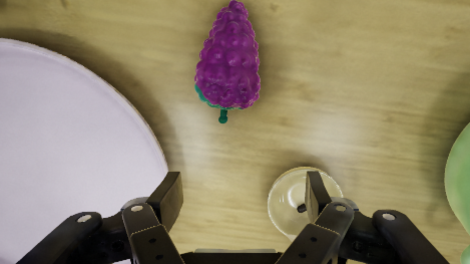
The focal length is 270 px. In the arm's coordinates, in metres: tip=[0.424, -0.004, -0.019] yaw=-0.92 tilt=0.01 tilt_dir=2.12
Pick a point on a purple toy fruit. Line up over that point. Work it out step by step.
Purple toy fruit: at (224, 70)
Going straight down, the gripper lands at: (248, 143)
Offset right in the picture: about -0.015 m
Offset up in the picture: about 0.065 m
Picture right, in the arm's axes = (cos(yaw), sin(yaw)) = (cos(-0.92), sin(-0.92)) = (0.606, -0.796)
Picture up, in the arm's axes = (-sin(yaw), cos(yaw)) = (0.796, 0.606)
Move = offset right * picture right + offset up * picture up = -0.015 * (0.606, -0.796) + 0.065 * (0.796, 0.606) = (0.043, 0.051) m
Goal = tip + move = (0.424, -0.004) + (0.043, 0.051) = (0.467, 0.047) m
Length of the move = sqrt(0.043^2 + 0.051^2) = 0.067 m
Lined up to begin with (within 0.02 m)? 0.067 >= 0.02, so no
